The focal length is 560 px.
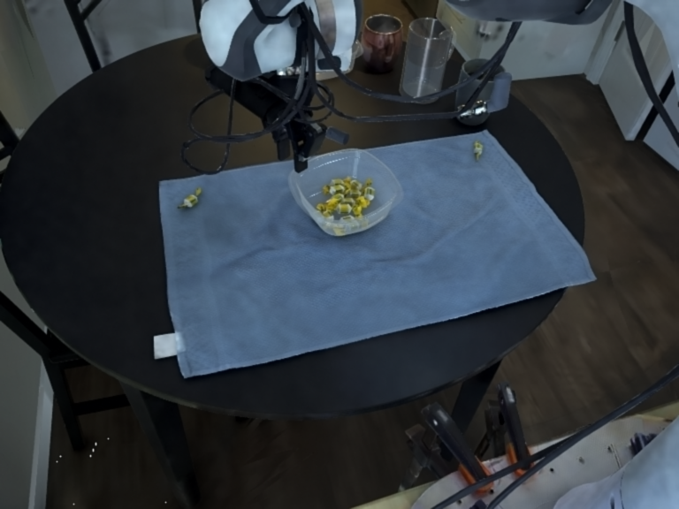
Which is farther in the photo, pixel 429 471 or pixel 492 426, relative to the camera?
pixel 429 471

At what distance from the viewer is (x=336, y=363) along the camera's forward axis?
2.563 ft

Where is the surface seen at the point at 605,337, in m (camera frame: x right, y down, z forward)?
(0.829, 0.258, 1.760)

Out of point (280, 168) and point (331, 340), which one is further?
point (280, 168)

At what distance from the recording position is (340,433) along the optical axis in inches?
58.88

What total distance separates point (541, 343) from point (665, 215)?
868 mm

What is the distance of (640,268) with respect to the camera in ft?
6.44

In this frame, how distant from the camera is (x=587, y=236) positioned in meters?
2.05

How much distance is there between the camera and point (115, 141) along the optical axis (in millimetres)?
1072

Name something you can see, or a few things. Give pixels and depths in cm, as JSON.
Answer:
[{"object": "clear plastic bowl", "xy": [356, 167], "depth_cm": 101.4}, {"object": "black chair", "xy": [51, 346], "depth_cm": 110.7}, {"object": "blue towel", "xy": [423, 262], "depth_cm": 89.7}, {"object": "copper mug", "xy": [388, 39], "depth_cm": 122.1}, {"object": "clear cylindrical container", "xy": [425, 41], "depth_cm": 110.6}]

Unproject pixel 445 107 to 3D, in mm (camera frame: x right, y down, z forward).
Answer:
(227, -316, 1210)

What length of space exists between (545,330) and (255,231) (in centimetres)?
117.7

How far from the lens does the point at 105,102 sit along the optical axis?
115.3cm

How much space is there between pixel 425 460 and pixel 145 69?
3.301ft

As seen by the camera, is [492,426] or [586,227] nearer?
[492,426]

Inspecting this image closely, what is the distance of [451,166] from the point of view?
1071mm

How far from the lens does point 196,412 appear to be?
4.947ft

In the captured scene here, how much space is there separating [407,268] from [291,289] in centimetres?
18.5
